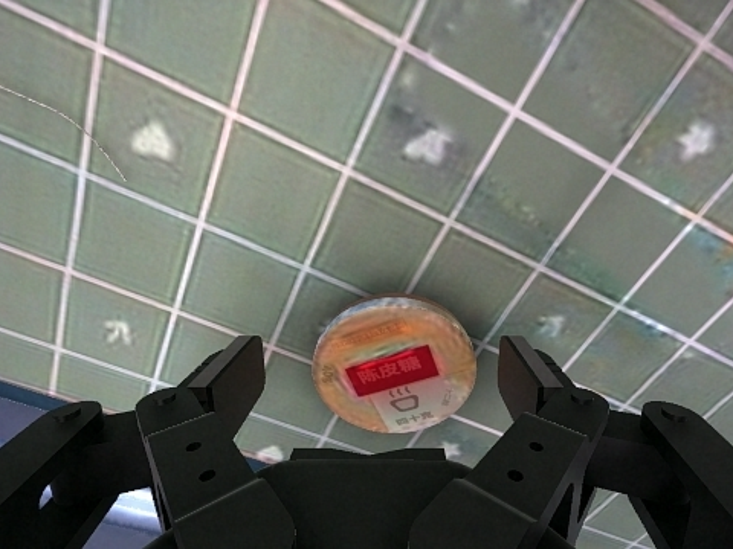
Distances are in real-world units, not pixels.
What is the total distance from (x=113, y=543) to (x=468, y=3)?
1.431ft

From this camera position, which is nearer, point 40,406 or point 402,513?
point 402,513

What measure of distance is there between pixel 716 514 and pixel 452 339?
0.116 m

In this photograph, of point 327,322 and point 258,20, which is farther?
point 327,322

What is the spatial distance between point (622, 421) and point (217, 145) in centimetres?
16.4

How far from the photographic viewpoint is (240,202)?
0.547 feet

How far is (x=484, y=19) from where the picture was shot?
0.426 feet

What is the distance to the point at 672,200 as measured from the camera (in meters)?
0.152

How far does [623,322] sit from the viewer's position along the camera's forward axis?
17.9 centimetres

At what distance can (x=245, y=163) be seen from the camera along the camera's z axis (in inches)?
6.27

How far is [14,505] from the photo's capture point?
0.070 meters

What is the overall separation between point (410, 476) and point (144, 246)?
6.36 inches

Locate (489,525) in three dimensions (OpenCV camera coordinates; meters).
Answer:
(0.016, 0.033, 0.049)

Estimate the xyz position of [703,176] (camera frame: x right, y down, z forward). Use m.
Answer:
(0.140, -0.041, 0.146)

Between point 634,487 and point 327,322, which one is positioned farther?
point 327,322

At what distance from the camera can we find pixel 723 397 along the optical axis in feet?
0.643

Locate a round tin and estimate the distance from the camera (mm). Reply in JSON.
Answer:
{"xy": [429, 356], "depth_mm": 178}

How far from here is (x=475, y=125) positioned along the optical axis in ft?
0.477
